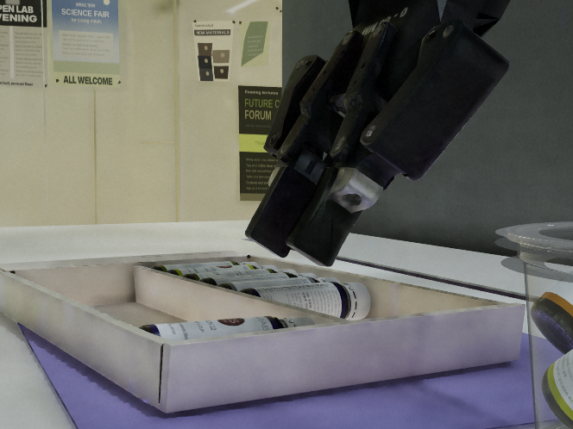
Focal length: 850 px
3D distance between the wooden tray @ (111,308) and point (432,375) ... 23.6 cm.
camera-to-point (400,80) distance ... 35.8 cm.
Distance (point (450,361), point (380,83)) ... 12.4 cm.
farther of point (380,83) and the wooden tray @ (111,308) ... The wooden tray @ (111,308).
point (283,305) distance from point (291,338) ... 7.2 cm.
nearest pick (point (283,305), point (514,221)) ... Point (283,305).
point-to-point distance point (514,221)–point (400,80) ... 58.9 cm.
